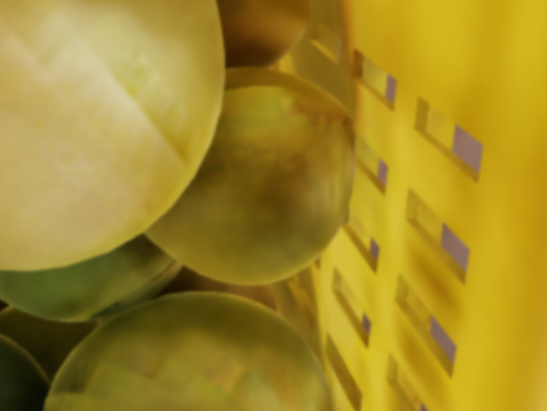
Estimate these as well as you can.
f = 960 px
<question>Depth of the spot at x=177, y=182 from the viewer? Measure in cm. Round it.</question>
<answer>approximately 15 centimeters</answer>
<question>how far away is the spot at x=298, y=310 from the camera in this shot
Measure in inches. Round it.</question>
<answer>approximately 10 inches</answer>
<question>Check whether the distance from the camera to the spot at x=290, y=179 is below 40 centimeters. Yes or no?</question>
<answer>yes</answer>
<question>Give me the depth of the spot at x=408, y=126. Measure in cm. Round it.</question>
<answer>approximately 17 centimeters</answer>
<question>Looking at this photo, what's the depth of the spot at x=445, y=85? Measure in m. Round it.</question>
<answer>approximately 0.15 meters</answer>
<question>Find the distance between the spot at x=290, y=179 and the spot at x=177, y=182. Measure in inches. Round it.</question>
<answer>approximately 1 inch</answer>
